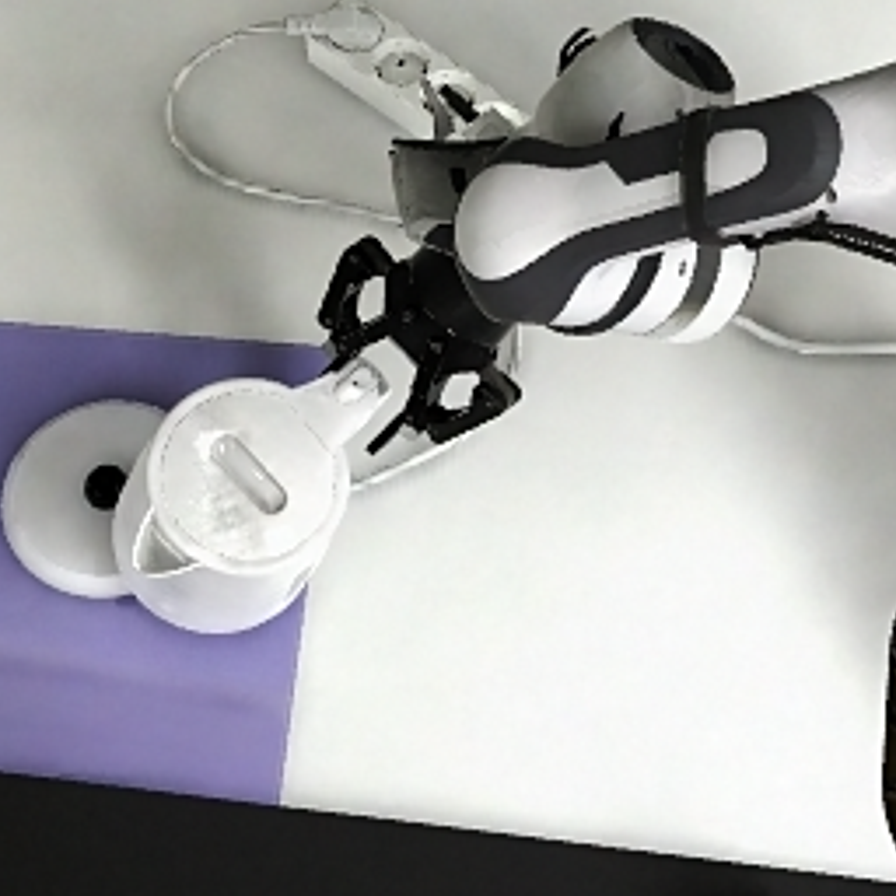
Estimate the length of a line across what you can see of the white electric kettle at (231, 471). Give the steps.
Real size ≈ 12.2 cm
Opposite edges: (154, 433), (337, 524)
Apparent size = √((337 − 154)² + (524 − 433)²) = 204 px
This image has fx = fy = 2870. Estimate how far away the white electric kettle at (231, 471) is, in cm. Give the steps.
Depth = focal length × real size ÷ apparent size = 2870 × 12.2 ÷ 204 = 171.6 cm
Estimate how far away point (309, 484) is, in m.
1.736
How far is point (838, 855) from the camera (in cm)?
183.1
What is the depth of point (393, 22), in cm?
204.3
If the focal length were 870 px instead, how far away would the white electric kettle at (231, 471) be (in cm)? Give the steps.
Depth = focal length × real size ÷ apparent size = 870 × 12.2 ÷ 204 = 52.0 cm
